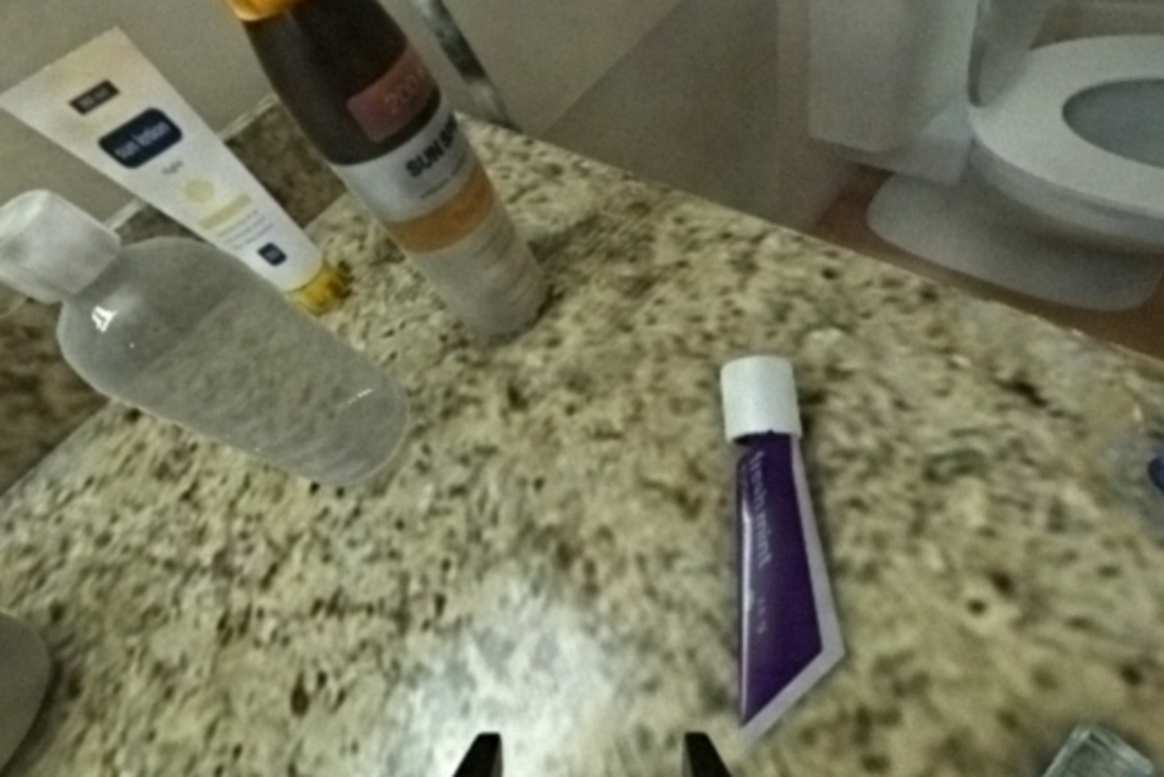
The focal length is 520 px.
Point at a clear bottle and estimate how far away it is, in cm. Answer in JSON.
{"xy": [185, 363], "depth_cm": 17.0}
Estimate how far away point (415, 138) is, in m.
0.189
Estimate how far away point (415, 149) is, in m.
0.192
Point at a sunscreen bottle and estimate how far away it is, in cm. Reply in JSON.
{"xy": [428, 170], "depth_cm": 19.9}
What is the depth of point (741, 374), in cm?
20.1
